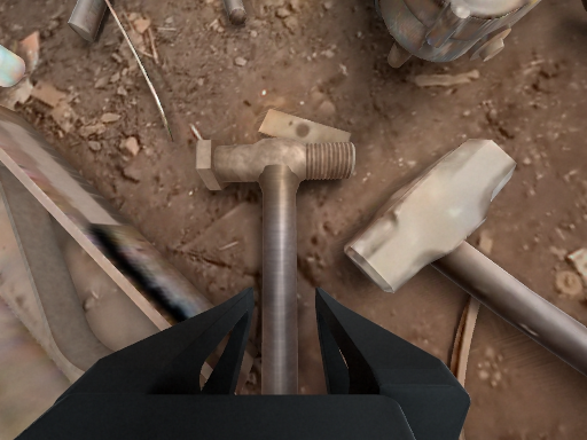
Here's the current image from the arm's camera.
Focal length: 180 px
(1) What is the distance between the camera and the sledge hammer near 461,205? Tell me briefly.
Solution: 9.6 centimeters or so.
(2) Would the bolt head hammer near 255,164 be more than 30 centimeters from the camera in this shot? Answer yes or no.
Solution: no
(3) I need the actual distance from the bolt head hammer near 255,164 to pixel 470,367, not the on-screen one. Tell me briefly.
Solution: That's roughly 20.5 centimeters.
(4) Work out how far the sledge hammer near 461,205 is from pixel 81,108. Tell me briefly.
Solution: About 31.9 centimeters apart.
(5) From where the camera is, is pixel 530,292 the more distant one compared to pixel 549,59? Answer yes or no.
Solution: no
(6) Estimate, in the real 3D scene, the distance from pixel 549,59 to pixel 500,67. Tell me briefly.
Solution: About 3.7 centimeters apart.
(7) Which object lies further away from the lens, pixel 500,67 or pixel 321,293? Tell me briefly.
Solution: Pixel 500,67 is more distant.
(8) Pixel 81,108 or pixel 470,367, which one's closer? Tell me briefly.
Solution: It's pixel 470,367.
